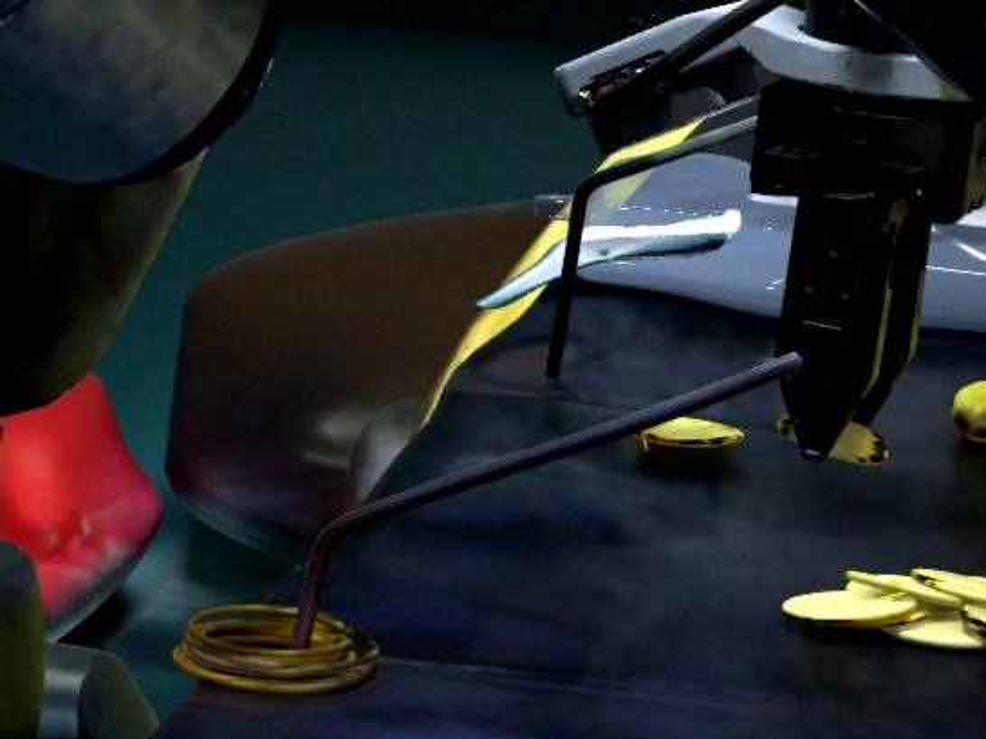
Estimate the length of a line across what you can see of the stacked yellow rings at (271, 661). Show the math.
Physical size ≈ 4.8 cm
Edge pixels: (173, 660), (371, 664)
Apparent size = sqrt((371 - 173)^2 + (664 - 660)^2) = 198 px
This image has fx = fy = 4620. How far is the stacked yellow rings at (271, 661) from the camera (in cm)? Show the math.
Depth = focal length * physical size / apparent size = 4620 * 4.8 / 198 = 112.0 cm
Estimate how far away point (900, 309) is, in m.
1.319
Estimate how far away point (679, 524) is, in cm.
130.8
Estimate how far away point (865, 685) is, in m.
1.153
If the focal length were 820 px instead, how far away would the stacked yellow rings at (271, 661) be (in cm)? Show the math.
Depth = focal length * physical size / apparent size = 820 * 4.8 / 198 = 19.9 cm
